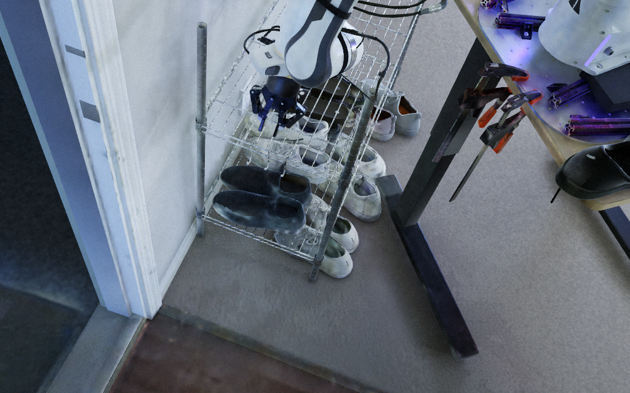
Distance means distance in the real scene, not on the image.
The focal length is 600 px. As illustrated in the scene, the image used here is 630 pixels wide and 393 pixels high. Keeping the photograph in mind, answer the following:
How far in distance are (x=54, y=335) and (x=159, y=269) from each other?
0.38 meters

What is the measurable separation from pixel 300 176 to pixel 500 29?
0.79 m

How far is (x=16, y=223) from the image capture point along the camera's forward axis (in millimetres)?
1946

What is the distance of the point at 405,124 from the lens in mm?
2293

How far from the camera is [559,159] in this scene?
1.15 meters

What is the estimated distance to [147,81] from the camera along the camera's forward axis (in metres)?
1.16

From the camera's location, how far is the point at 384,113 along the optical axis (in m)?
2.30

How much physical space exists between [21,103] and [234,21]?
1.07 metres

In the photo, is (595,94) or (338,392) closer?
(595,94)

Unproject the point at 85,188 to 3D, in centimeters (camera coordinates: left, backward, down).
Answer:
(45.7, -120.2, -1.7)

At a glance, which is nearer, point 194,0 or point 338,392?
point 194,0

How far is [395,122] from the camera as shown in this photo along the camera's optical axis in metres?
2.32

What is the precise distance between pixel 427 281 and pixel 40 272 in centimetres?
121.8

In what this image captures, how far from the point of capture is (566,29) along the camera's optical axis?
117.3cm

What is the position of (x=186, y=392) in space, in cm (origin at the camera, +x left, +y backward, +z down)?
(36.5, -170.3, 55.6)

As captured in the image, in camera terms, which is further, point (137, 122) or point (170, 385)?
point (170, 385)

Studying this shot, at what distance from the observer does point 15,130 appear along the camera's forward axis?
213.8cm
